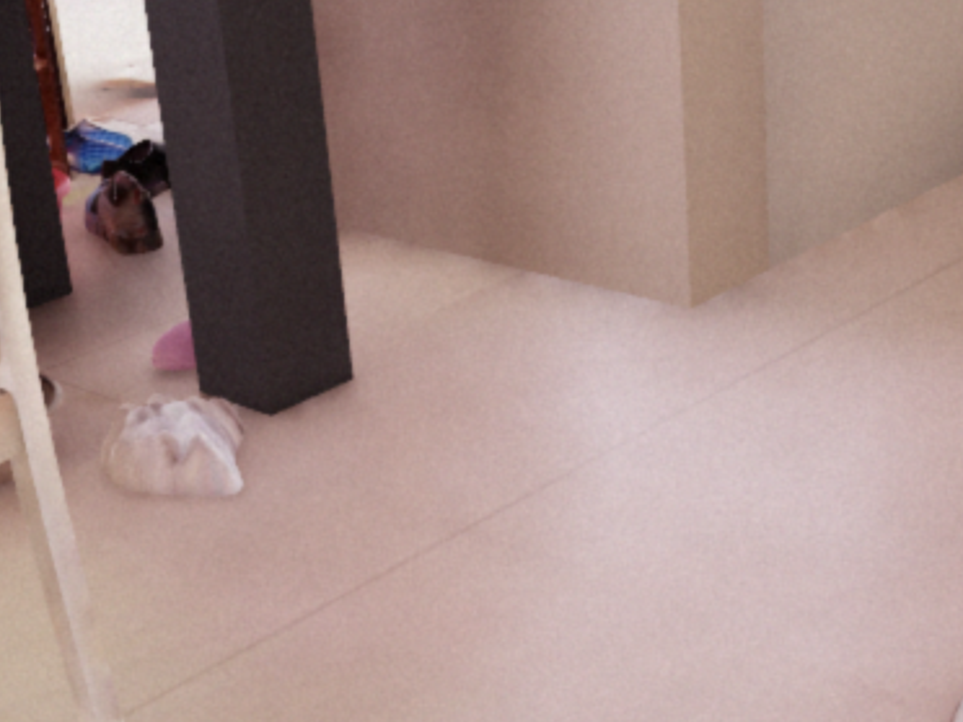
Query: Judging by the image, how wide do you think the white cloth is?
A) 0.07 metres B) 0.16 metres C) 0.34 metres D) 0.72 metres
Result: B
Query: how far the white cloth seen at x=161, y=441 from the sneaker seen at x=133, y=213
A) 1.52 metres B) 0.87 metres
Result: B
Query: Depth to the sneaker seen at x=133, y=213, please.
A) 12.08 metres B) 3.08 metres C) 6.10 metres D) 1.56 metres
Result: B
